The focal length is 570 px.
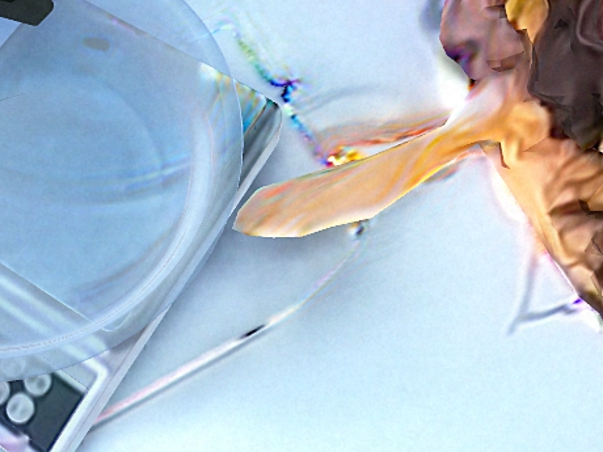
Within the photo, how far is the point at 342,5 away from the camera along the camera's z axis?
1.203 ft

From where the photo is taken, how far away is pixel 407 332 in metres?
0.307

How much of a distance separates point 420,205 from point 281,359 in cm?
11.6

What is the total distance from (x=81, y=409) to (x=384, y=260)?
0.571ft

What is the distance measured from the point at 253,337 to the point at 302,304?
0.031 m

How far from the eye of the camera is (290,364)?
29.4 cm

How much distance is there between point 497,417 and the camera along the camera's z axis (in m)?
0.300

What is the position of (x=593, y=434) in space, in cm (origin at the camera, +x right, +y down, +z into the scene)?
(14.0, 10.3, 30.4)

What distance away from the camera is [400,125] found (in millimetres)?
345

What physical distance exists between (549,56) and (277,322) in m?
0.202

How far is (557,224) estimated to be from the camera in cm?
32.8

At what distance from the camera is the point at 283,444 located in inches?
11.06

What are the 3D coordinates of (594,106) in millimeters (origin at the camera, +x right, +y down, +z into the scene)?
(149, -62, 328)

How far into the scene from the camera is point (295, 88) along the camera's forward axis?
1.130 ft

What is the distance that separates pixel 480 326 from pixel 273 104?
0.159 m

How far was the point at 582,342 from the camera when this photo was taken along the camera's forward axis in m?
0.318

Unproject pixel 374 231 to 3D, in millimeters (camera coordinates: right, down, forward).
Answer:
(37, 3, 322)

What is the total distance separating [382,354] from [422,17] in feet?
0.685
